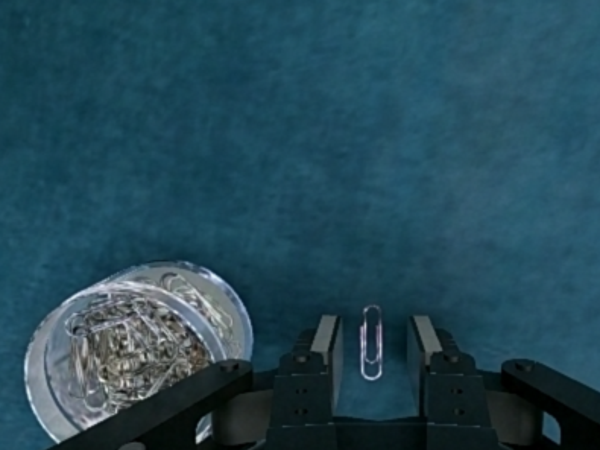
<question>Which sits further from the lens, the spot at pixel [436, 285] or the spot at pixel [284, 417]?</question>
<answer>spot at pixel [436, 285]</answer>
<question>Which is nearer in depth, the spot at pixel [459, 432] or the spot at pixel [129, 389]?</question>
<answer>spot at pixel [459, 432]</answer>
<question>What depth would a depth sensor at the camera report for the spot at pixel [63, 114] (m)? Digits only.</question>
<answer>0.186</answer>
